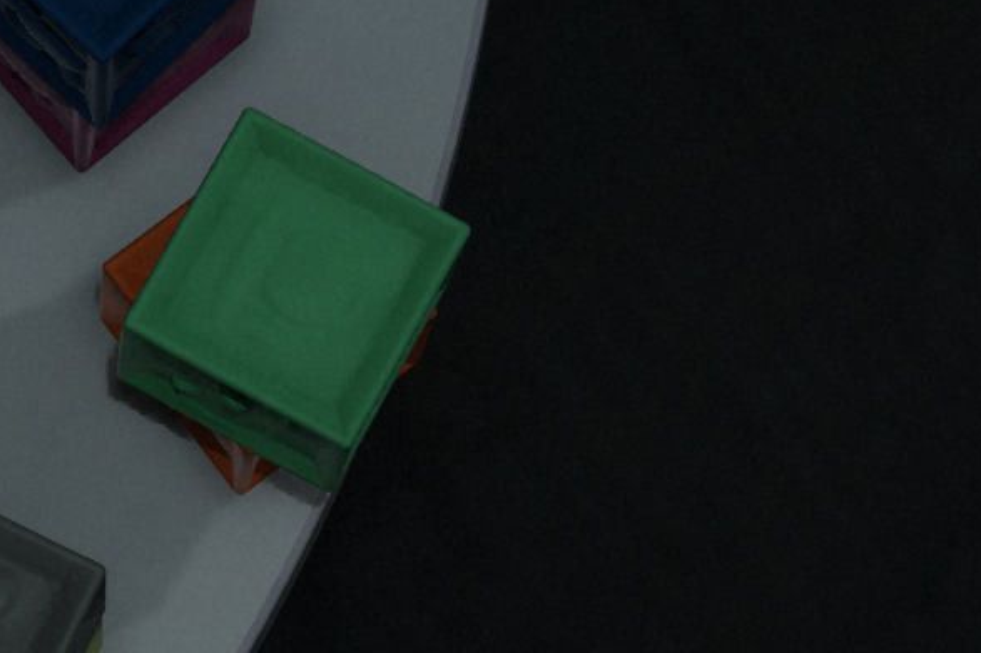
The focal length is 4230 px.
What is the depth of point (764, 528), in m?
1.72
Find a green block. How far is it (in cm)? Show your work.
Location: (310, 359)
Edges: (172, 234), (404, 362)
Size in the image = sqrt((404 - 172)^2 + (362 - 234)^2) = 265 px
Real size: about 5.5 cm
Distance = focal length * real size / size in the image = 4230 * 5.5 / 265 = 87.8 cm
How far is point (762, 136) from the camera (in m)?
1.77
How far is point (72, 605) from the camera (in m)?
0.86
